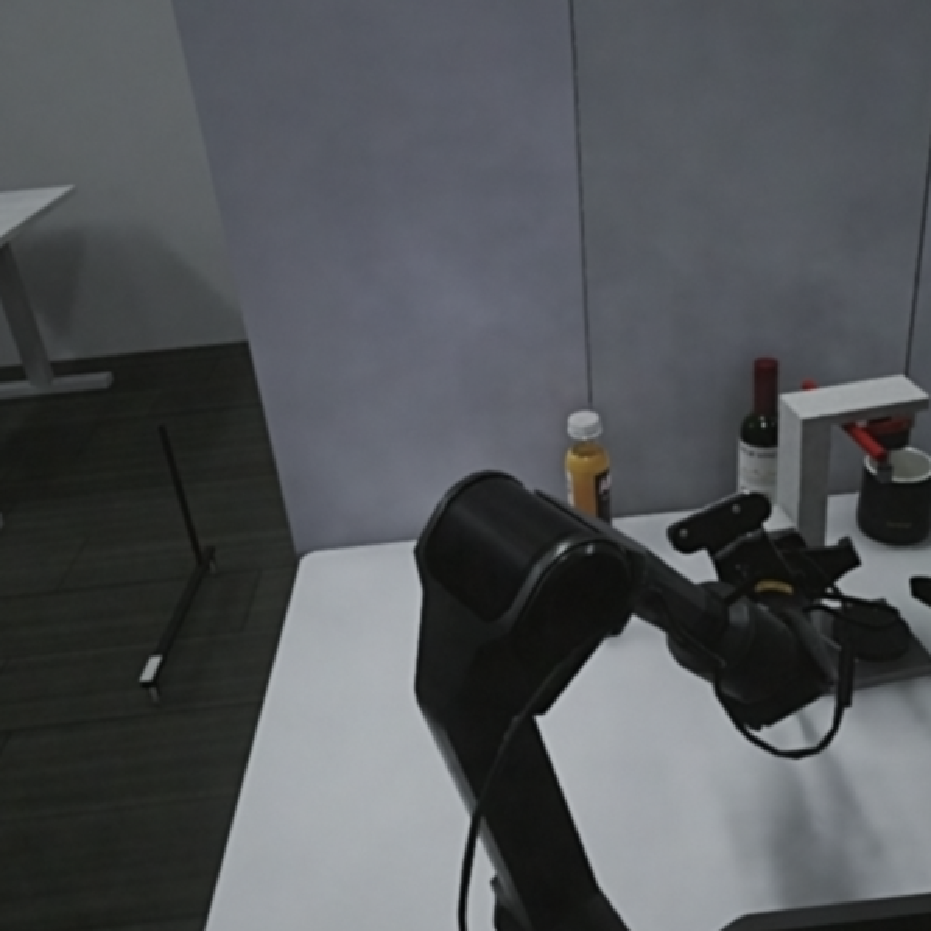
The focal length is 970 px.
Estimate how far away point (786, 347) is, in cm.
120.3
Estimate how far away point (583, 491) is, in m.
1.173
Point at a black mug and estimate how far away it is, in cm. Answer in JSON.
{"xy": [892, 519], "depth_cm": 117.1}
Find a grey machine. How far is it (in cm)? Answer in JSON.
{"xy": [895, 416], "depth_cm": 88.6}
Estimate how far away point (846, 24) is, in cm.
103.9
